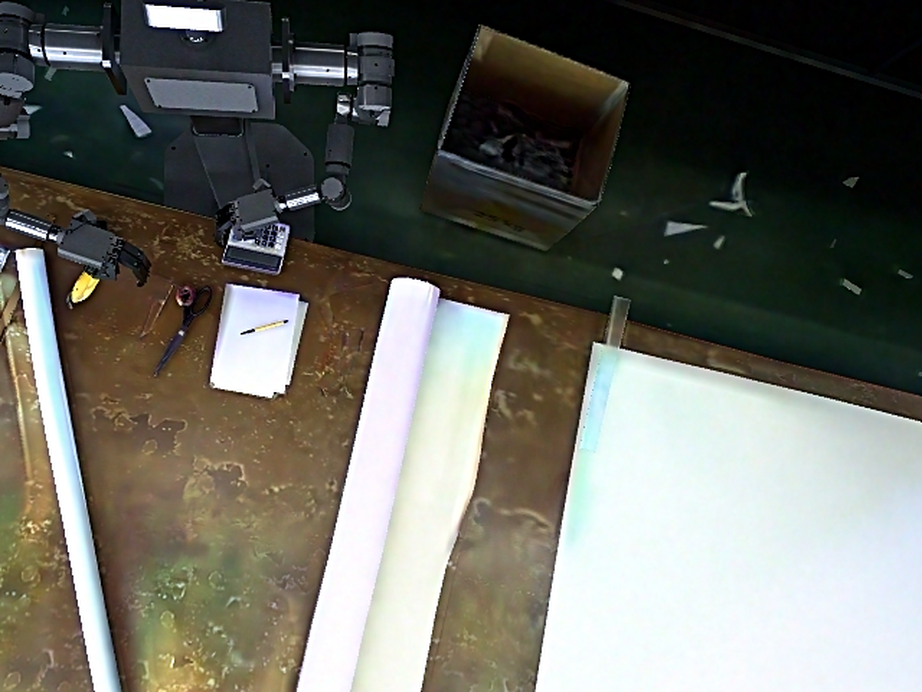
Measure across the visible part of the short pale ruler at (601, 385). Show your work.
Physical size ≈ 49.9 cm
Opposite edges: (587, 449), (622, 297)
Apparent size = √((622 - 587)² + (449 - 297)²) = 156 px
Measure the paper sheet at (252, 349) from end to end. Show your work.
Physical size ≈ 28.5 cm
Opposite edges: (247, 387), (262, 289)
Apparent size = √((262 - 247)² + (387 - 289)²) = 99 px
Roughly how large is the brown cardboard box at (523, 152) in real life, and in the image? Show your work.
Physical size ≈ 76.9 cm
Opposite edges: (497, 234), (557, 53)
Apparent size = √((557 - 497)² + (234 - 53)²) = 191 px
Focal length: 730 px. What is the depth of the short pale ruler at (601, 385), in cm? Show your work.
Distance from the camera = focal length · physical size / apparent size = 730 · 49.9 / 156 = 233.5 cm
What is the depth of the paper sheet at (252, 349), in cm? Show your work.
Distance from the camera = focal length · physical size / apparent size = 730 · 28.5 / 99 = 210.2 cm
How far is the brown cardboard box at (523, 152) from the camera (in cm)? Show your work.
Distance from the camera = focal length · physical size / apparent size = 730 · 76.9 / 191 = 293.9 cm
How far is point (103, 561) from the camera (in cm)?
192.5
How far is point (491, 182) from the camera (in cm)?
267.2
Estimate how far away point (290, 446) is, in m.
2.063
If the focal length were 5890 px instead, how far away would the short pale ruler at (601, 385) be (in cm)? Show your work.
Distance from the camera = focal length · physical size / apparent size = 5890 · 49.9 / 156 = 1884.0 cm
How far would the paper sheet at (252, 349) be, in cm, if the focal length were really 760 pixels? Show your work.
Distance from the camera = focal length · physical size / apparent size = 760 · 28.5 / 99 = 218.8 cm
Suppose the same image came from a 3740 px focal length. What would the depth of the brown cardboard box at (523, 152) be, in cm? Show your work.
Distance from the camera = focal length · physical size / apparent size = 3740 · 76.9 / 191 = 1505.8 cm
